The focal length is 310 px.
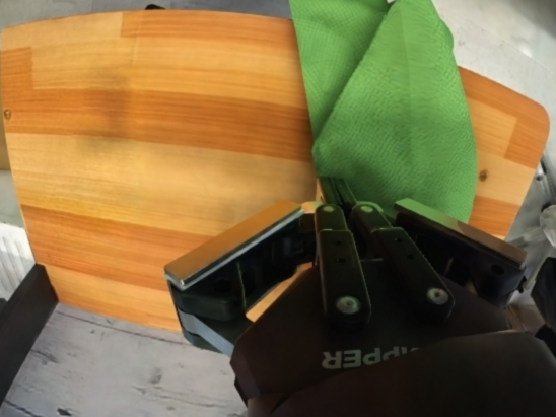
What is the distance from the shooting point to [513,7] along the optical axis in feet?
1.768

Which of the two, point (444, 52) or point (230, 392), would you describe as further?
point (230, 392)

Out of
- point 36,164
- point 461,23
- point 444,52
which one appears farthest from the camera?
point 461,23

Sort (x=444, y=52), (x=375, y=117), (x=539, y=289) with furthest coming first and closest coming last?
(x=539, y=289)
(x=375, y=117)
(x=444, y=52)

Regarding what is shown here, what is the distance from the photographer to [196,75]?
15.0 centimetres

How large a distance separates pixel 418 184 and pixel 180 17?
0.153 meters

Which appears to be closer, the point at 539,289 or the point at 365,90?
the point at 365,90

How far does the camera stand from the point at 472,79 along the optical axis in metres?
0.147

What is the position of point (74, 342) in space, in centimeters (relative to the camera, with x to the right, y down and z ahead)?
(-17.8, 11.7, 21.0)

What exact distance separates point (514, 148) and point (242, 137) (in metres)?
0.184

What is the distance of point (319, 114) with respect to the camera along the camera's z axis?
154mm

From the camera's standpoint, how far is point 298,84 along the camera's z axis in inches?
6.03

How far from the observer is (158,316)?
0.240m

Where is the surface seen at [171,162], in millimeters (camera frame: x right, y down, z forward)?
(-63, -27, 174)

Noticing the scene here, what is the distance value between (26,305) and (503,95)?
0.388 m

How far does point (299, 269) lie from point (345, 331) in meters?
0.143

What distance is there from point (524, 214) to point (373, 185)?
3.583 feet

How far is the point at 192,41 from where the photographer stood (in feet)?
0.461

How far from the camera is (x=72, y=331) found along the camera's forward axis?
21.9cm

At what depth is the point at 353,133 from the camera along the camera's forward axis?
142 mm

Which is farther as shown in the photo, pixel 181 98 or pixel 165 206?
pixel 165 206

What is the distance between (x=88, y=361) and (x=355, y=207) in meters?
0.240

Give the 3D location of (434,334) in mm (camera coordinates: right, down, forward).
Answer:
(41, 33, 68)
